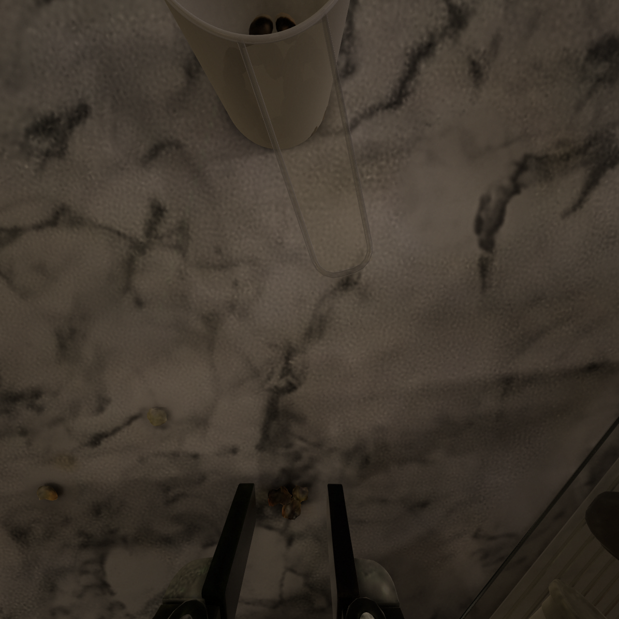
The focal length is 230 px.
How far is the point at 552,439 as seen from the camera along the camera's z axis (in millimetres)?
115

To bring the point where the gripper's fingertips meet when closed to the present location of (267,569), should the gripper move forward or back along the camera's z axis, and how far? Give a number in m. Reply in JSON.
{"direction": "forward", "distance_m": 0.018}

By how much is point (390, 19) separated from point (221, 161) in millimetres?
84

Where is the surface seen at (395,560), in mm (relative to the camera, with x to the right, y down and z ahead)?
(47, 138, 124)

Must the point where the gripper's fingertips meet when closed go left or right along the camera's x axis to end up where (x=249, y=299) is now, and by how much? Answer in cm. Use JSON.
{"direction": "left", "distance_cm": 1.8}

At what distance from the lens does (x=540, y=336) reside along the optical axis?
0.106 m

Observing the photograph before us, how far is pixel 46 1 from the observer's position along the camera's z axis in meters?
0.082

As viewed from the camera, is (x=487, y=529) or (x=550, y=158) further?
(x=487, y=529)

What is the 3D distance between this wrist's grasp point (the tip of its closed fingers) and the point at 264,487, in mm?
17

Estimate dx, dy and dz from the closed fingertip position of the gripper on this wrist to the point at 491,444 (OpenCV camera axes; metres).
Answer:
(0.101, -0.020, 0.009)

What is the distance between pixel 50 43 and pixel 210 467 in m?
0.188

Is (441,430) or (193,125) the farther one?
(441,430)

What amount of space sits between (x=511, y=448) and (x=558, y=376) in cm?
4.3

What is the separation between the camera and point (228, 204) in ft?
0.310

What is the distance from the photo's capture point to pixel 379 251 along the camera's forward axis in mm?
99

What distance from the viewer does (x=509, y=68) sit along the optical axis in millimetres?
89

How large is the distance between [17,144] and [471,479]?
25.5 cm

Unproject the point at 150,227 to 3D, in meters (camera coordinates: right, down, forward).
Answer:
(-0.067, -0.035, 0.095)

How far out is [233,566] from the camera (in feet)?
0.248

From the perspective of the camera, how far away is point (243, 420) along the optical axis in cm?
11.0

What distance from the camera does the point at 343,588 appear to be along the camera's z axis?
6.8 centimetres

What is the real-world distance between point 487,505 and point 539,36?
0.213 meters

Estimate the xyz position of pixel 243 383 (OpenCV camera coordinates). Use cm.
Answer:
(-3.1, 3.5, 10.7)

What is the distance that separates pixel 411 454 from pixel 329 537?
5.3 cm

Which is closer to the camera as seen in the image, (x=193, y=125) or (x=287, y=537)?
(x=193, y=125)
